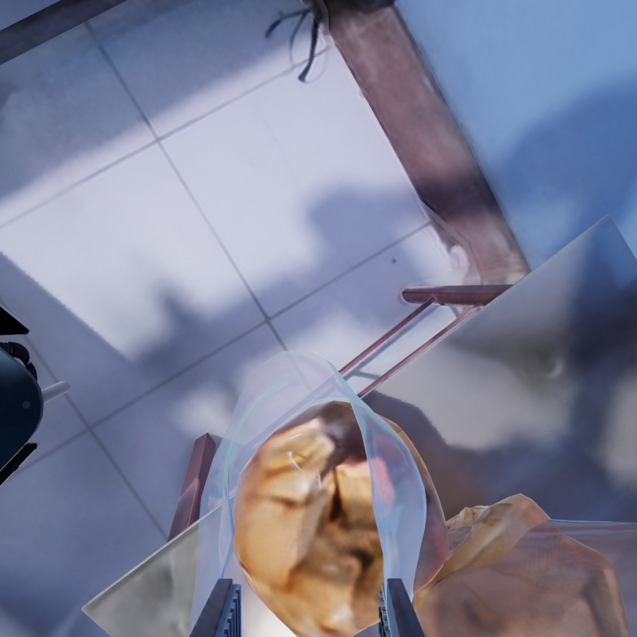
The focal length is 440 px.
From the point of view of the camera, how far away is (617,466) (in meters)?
0.35

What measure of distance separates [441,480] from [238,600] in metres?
0.23

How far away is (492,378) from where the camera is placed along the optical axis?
331 millimetres

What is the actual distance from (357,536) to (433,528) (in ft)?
0.12

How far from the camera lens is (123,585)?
11.90 inches

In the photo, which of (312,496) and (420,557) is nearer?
(420,557)

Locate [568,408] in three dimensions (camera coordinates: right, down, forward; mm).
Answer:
(196, 70, 340)

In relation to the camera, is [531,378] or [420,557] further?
[531,378]

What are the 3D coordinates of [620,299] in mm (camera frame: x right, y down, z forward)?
(238, -15, 342)

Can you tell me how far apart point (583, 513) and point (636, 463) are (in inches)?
2.36

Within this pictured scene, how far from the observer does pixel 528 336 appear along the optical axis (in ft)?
1.09

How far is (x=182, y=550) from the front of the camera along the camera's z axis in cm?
30.6

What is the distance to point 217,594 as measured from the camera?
0.449 ft

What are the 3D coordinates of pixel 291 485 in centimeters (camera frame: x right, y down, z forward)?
(-1.4, 8.9, 23.5)

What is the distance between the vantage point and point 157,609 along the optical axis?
1.004ft

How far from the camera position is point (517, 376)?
0.33m

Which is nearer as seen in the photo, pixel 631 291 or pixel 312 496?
pixel 312 496

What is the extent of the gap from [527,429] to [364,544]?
0.18m

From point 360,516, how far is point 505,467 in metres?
0.17

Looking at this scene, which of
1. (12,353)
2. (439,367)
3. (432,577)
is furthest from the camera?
(12,353)

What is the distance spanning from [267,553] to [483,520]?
12.2cm

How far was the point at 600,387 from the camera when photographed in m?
0.34

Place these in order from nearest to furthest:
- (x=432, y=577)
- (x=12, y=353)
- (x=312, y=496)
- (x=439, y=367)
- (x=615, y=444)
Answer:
1. (x=432, y=577)
2. (x=312, y=496)
3. (x=439, y=367)
4. (x=615, y=444)
5. (x=12, y=353)
